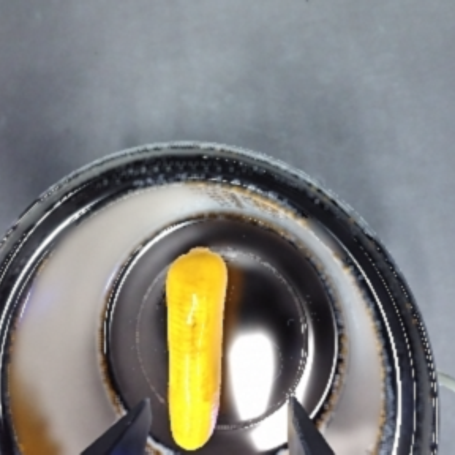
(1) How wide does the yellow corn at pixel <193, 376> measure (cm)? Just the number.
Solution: 3.5
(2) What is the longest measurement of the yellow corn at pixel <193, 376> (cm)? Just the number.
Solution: 12.6
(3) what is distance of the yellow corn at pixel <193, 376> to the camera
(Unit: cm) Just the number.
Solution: 18.5
